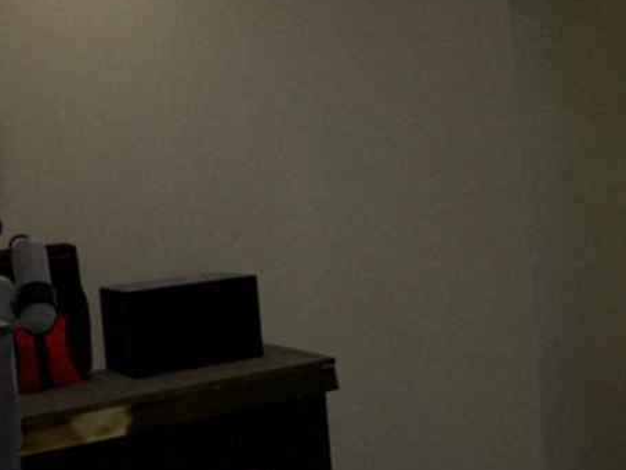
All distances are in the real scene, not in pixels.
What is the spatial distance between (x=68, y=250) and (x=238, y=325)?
632 millimetres

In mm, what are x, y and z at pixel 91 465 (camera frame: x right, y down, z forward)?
(-765, 795, 3429)

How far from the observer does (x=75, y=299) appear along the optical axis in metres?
3.313

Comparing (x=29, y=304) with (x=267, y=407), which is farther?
(x=267, y=407)

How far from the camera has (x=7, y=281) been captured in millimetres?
2347

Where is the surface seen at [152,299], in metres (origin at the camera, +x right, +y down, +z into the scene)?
(-0.529, 0.212, 3.259)

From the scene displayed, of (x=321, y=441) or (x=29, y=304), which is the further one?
(x=321, y=441)

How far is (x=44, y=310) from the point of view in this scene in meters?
2.338

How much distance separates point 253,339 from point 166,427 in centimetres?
47.5

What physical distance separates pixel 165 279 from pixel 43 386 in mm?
602

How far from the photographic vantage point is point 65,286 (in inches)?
129.40

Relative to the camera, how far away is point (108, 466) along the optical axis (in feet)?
11.351

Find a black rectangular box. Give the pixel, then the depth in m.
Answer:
[192, 337], 3.332 m

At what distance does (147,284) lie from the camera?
3.430m

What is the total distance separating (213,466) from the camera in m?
3.668

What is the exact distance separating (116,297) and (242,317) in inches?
17.22

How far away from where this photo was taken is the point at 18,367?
3141mm

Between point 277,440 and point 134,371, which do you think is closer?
point 134,371
